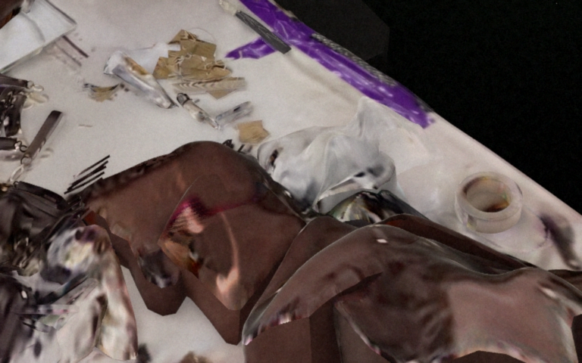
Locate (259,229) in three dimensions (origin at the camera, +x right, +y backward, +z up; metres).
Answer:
(-0.056, -3.332, -0.086)

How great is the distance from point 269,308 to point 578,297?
1.662ft

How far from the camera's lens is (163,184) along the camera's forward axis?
3.418 meters

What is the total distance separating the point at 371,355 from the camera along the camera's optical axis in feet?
9.421

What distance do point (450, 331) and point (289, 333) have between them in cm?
28.3

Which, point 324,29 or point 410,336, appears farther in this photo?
point 324,29

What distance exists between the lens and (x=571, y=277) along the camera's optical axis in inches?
131.51

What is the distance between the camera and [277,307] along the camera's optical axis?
3030mm

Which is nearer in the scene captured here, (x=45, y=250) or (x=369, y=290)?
(x=369, y=290)

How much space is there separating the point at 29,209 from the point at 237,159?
39.7 centimetres

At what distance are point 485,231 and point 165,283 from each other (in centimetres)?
60.6

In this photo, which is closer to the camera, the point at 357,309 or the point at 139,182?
the point at 357,309

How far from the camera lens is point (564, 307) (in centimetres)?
289.2

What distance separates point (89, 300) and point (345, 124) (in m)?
0.637

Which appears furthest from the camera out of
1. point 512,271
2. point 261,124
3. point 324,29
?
point 324,29

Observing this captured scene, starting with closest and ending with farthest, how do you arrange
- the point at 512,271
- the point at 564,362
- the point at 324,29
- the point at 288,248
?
the point at 564,362, the point at 512,271, the point at 288,248, the point at 324,29

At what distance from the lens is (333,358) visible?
9.915 feet

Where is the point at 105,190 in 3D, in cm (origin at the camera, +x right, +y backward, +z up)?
(-34.2, -343.8, -1.6)

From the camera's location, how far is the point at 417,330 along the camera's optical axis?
290.2 cm

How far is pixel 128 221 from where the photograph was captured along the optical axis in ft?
11.057

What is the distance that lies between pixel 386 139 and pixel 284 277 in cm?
40.7

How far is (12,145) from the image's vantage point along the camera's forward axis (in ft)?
11.704

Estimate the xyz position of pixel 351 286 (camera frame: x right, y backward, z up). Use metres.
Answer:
(0.096, -2.976, -0.168)
